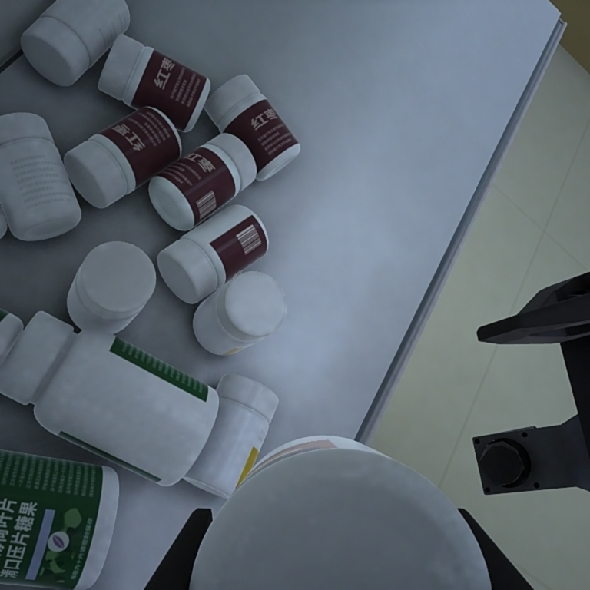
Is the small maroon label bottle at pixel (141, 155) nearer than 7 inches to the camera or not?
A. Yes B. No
B. No
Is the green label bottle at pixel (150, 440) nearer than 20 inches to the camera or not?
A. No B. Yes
B. Yes
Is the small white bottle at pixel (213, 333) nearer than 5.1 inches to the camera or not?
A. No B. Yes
A. No
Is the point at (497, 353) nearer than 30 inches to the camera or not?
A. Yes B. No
B. No
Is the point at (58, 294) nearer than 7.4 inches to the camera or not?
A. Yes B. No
B. No
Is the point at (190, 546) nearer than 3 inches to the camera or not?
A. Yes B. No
B. No
